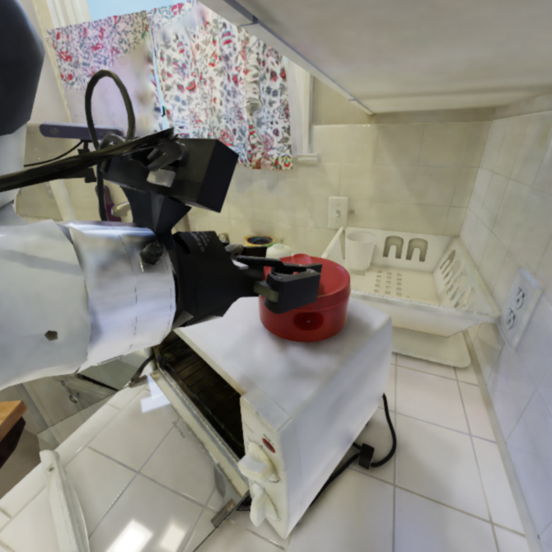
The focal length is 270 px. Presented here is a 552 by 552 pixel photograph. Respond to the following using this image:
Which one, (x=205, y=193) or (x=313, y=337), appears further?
(x=313, y=337)

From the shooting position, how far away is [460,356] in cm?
55.5

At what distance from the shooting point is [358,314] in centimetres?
36.8

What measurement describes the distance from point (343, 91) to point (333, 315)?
31.1cm

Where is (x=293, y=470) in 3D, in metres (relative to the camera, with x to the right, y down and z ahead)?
(0.017, 0.178, 0.253)

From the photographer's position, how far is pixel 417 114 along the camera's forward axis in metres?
0.72

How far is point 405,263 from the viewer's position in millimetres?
875

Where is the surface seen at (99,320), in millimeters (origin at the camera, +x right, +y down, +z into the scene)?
(-88, 22, 138)

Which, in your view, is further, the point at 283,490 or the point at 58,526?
the point at 58,526

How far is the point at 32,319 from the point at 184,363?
1.449ft

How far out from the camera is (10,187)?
9.6cm

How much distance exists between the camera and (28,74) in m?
0.12

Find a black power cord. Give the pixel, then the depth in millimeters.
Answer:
(366, 460), 377 millimeters

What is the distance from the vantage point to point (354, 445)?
397mm

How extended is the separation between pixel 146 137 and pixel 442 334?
66.1cm

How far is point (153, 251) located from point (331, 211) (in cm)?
84.2

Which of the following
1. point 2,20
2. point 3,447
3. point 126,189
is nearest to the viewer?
point 2,20

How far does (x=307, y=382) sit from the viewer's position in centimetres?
27.1

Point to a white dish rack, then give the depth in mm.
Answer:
[430, 306], 493 mm
